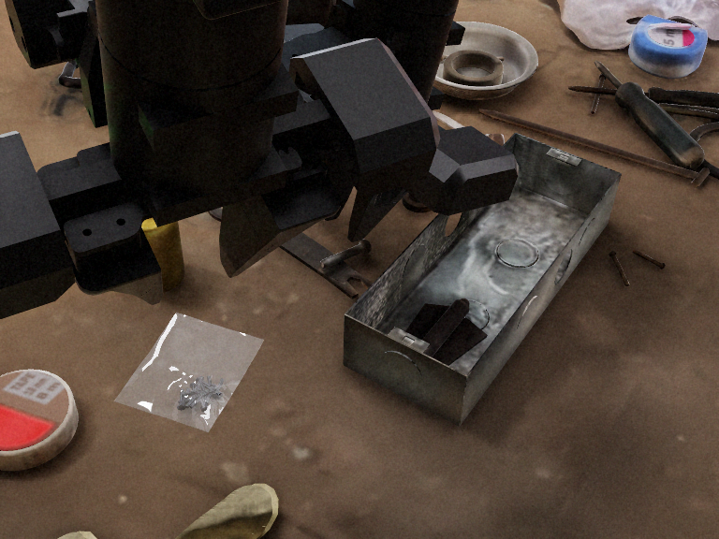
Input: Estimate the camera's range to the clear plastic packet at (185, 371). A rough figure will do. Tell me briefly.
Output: Estimated at 0.56 m.
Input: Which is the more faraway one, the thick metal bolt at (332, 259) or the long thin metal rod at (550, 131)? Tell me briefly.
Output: The long thin metal rod, it's more distant.
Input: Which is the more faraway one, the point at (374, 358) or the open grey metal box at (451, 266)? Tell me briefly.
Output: The open grey metal box at (451, 266) lies farther out.
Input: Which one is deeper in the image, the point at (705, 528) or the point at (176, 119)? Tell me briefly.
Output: Farther: the point at (705, 528)
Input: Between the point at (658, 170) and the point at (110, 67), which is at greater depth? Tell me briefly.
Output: The point at (658, 170), by depth.
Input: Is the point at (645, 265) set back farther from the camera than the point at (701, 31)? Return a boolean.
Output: False
